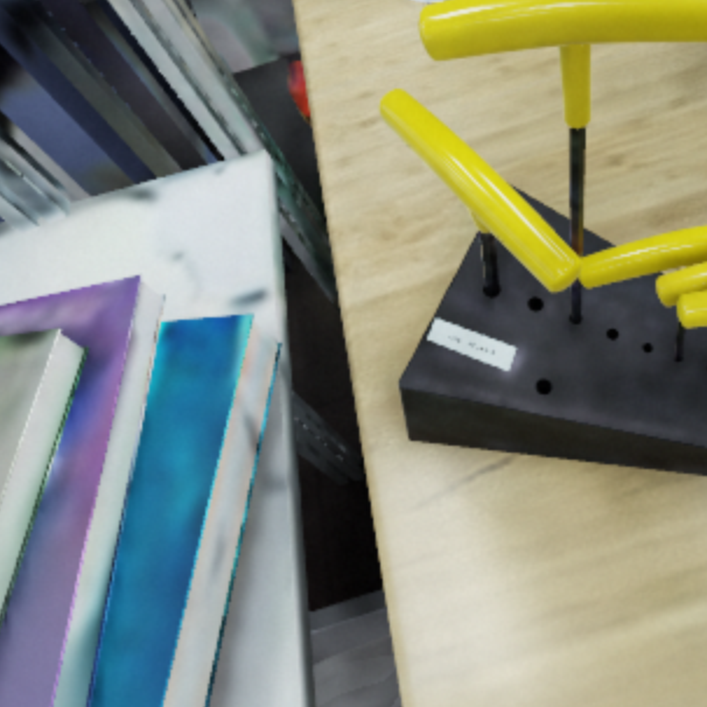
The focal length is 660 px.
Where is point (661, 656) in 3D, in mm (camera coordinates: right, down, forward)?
(129, 124, 270)

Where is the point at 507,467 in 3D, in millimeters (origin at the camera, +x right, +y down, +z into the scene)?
(79, 55, 328)

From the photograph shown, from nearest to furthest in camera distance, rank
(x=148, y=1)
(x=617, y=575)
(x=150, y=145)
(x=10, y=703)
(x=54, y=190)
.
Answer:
1. (x=617, y=575)
2. (x=10, y=703)
3. (x=148, y=1)
4. (x=54, y=190)
5. (x=150, y=145)

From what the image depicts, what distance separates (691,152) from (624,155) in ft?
0.135

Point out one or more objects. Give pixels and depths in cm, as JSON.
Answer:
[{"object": "violet book", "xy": [50, 628], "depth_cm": 32.8}, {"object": "blue book", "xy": [162, 556], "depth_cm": 35.3}]

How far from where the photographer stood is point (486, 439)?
328mm

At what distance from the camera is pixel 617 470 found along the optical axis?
30.7 cm

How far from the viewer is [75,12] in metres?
0.955

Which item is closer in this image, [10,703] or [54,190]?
[10,703]

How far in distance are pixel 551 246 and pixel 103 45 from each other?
3.232 feet

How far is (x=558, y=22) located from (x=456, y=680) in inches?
10.46

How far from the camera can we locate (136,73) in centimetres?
104.4

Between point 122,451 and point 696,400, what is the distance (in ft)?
0.939

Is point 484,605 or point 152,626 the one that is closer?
point 484,605

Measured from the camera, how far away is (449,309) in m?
0.326

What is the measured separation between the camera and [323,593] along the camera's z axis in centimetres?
116.0

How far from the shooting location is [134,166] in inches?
50.37

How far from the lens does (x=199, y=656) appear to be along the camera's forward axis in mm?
349
